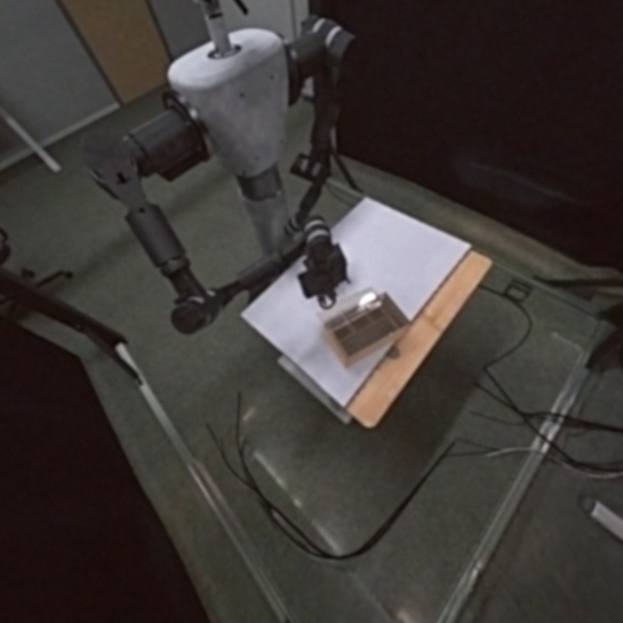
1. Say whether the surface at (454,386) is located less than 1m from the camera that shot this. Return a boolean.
false
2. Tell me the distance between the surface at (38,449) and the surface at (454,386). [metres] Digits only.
1.71
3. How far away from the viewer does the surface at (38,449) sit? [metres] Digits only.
0.80
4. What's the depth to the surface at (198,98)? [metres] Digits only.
0.61
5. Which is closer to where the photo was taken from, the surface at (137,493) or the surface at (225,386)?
surface at (137,493)
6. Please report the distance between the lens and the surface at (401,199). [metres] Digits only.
2.07
